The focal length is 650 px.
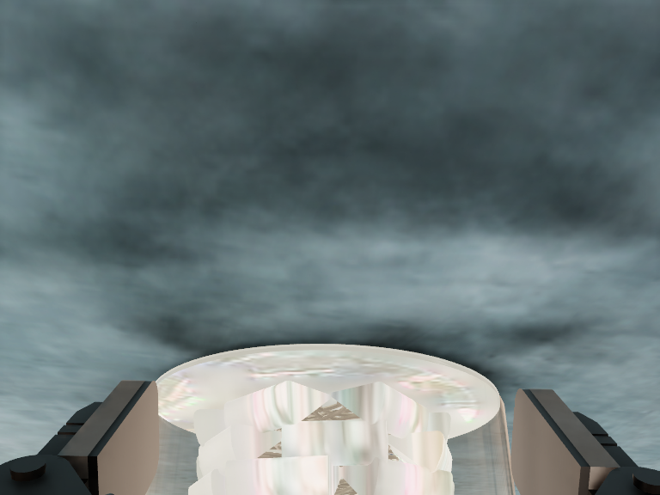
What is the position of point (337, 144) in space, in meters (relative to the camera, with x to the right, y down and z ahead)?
(0.001, -0.014, 0.087)

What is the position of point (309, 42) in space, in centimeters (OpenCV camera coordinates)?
(-0.2, -2.2, 7.1)

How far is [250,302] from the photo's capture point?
12.9 centimetres

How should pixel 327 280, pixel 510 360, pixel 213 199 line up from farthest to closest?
pixel 510 360 > pixel 327 280 > pixel 213 199

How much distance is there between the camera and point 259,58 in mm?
73

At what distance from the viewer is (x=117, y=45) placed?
0.237ft

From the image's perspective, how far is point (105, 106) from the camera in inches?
3.17

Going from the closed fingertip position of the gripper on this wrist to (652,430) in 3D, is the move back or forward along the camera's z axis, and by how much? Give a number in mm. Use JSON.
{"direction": "forward", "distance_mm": 59}

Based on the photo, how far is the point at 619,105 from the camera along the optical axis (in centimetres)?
7.9

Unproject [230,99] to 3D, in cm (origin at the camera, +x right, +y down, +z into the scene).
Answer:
(-1.2, -1.8, 7.9)

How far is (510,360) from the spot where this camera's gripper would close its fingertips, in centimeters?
4.4

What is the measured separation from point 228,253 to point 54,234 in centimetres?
2.8

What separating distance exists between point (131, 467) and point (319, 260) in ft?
0.182

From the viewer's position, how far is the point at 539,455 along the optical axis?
128mm

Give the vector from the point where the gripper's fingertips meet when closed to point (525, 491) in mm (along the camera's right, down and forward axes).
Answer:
(39, 12, -13)

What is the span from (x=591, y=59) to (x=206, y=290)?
8.0cm

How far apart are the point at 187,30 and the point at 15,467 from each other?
0.231 feet

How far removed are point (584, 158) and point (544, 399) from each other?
6.4 cm

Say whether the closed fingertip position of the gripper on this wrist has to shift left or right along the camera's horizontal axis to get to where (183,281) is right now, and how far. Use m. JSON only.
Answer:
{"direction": "left", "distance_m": 0.029}

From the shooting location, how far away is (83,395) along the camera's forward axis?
184 millimetres

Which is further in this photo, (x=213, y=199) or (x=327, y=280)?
(x=327, y=280)

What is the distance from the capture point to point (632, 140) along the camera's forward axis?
0.085 m

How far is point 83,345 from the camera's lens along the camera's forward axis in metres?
0.150

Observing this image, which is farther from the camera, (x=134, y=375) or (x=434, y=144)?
(x=134, y=375)

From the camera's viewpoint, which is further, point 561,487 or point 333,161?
point 561,487

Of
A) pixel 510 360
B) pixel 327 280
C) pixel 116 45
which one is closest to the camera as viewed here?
pixel 116 45

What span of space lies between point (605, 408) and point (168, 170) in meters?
0.152
